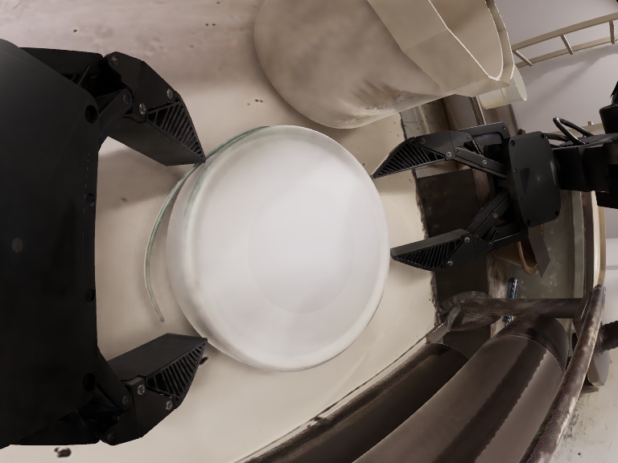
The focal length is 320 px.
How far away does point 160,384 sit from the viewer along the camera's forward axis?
120 millimetres

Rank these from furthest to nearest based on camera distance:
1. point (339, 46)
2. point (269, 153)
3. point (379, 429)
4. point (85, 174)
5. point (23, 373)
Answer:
point (379, 429)
point (269, 153)
point (339, 46)
point (85, 174)
point (23, 373)

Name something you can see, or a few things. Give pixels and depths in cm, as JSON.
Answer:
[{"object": "metal spatula", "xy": [543, 255], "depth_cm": 48.0}]

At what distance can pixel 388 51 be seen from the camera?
153 mm

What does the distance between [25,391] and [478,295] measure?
0.388 m

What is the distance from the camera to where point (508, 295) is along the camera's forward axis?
1.682ft

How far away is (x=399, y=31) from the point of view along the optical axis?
13.5 centimetres

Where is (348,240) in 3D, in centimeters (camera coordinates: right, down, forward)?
(2.8, 0.7, 22.8)

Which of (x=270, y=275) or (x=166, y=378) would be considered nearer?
(x=166, y=378)

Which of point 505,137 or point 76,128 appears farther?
point 505,137

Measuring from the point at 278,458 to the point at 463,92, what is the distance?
11.14 inches

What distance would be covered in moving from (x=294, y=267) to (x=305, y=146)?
0.080m

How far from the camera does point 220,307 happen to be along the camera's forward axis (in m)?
0.169

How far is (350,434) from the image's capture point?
21.1 cm

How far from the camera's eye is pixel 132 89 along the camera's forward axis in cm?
9.9

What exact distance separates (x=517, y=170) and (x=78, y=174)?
28.2 centimetres

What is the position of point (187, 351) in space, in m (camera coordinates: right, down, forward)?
(-0.060, 0.059, 0.142)

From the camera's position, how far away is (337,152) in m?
0.224
